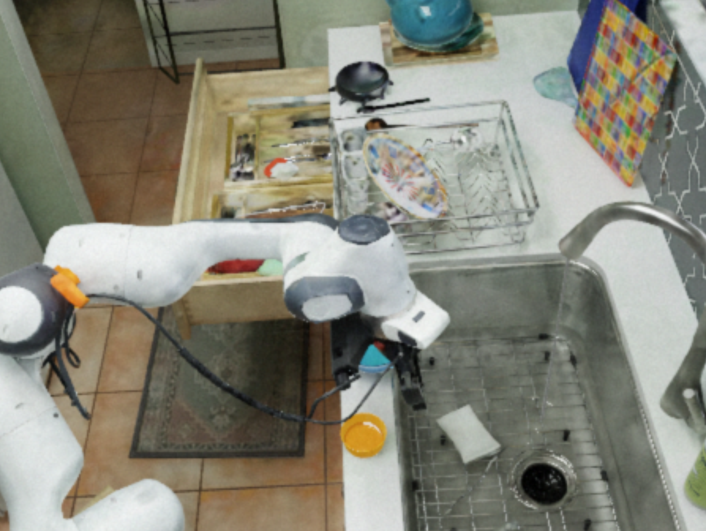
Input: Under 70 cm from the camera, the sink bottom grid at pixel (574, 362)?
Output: No.
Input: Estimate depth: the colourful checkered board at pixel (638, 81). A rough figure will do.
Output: 171 cm.
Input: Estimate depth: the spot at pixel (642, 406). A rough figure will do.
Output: 148 cm.
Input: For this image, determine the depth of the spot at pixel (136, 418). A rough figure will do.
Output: 259 cm.
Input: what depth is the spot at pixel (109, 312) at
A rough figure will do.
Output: 289 cm.
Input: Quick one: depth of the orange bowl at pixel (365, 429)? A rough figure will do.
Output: 144 cm.
